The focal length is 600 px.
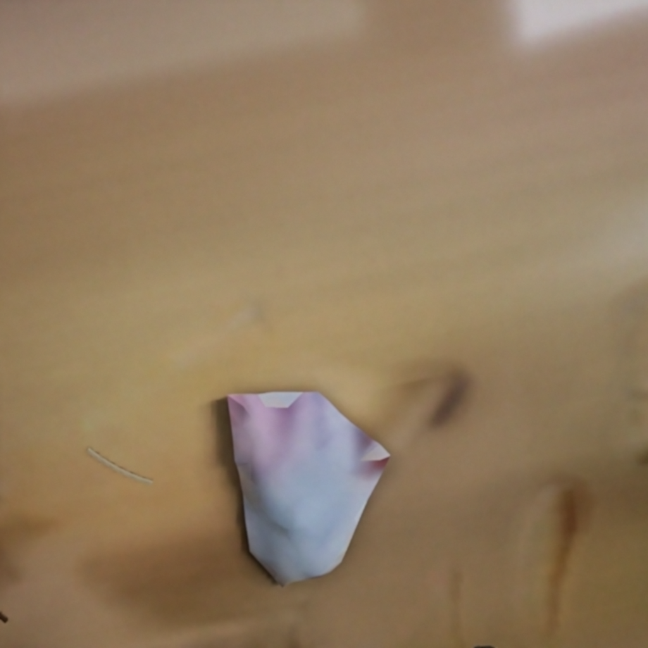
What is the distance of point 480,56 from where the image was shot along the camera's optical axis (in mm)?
110

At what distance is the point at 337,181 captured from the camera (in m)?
0.114

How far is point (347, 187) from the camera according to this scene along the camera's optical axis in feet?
0.375

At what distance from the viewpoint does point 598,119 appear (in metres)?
0.114

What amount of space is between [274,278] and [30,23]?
62mm

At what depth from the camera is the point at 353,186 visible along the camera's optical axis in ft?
0.375

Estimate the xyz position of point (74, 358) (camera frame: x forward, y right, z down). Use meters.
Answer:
(0.119, -0.050, 0.007)

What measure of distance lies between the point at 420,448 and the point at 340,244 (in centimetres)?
4.7

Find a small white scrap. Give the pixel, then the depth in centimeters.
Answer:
[326,479], 11.7 centimeters

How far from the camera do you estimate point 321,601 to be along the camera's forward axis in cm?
13.5

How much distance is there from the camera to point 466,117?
0.369 ft

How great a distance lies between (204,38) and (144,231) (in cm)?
3.6

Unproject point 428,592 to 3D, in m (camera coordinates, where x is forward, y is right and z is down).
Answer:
(0.136, 0.024, 0.061)

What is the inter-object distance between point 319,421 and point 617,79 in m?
0.086

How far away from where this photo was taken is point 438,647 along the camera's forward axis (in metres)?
0.139

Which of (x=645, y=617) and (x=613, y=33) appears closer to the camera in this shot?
(x=613, y=33)

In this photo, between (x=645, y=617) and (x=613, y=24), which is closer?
(x=613, y=24)
